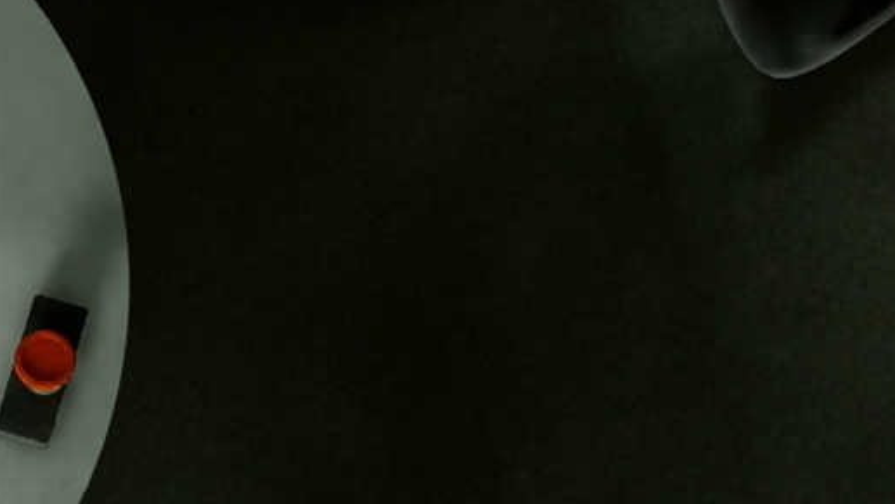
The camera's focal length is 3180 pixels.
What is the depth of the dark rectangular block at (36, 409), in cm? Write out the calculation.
Physical size ≈ 4.9 cm
Edge pixels: (3, 399), (58, 416)
Size in the image = √((58 - 3)² + (416 - 399)²) = 58 px
Distance = focal length × physical size / size in the image = 3180 × 4.9 / 58 = 268.7 cm
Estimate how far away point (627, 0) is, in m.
4.087
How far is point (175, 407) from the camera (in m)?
3.876
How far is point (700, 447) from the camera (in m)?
3.954
